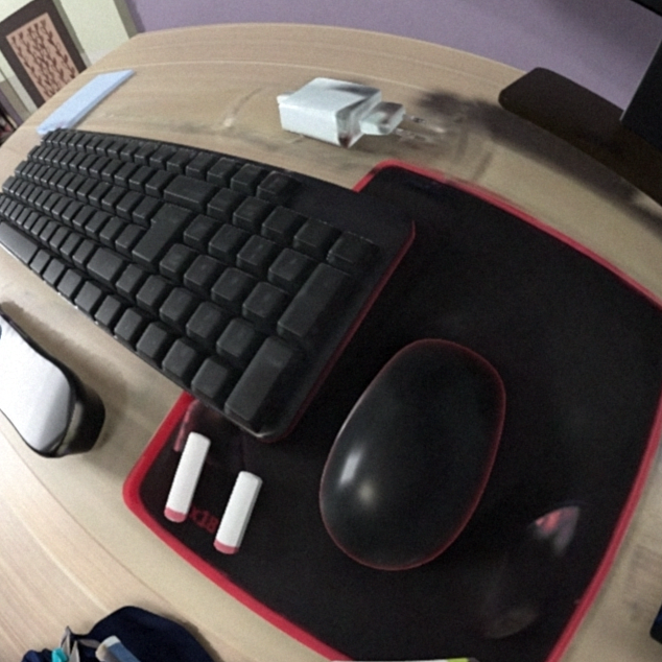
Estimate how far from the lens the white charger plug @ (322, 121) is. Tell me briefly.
Around 22.6 cm.

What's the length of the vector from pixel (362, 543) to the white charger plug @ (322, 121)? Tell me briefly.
Straight line: 23.4 cm.

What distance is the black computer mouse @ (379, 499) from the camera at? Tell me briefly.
Roughly 11.2 cm.

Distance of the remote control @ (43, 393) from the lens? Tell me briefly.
15.9 cm, roughly.

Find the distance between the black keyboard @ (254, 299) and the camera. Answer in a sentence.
That's 16.3 cm.

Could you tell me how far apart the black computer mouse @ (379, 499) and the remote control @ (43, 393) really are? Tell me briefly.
Around 17.2 cm, point to point.

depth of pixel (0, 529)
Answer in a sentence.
That's 23.2 cm.

